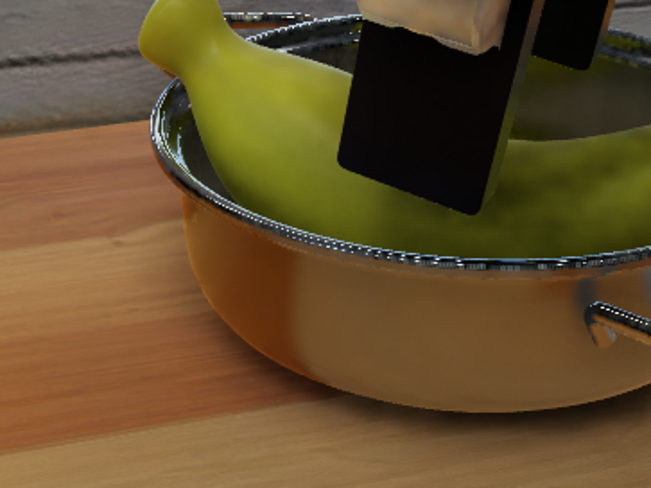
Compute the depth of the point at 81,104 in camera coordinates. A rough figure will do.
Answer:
0.32 m
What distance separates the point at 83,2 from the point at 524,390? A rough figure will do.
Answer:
0.14 m
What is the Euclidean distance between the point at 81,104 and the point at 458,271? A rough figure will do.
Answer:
0.14 m
